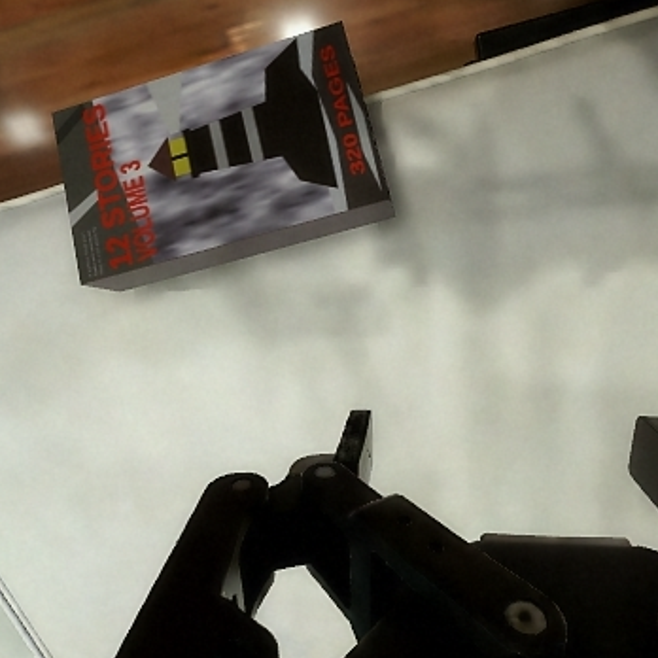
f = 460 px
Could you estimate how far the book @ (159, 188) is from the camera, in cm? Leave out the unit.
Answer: 26.1
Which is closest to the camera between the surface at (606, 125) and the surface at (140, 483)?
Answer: surface at (606, 125)
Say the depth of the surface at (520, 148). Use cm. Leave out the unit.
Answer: 24.4
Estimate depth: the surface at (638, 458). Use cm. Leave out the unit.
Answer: 13.1
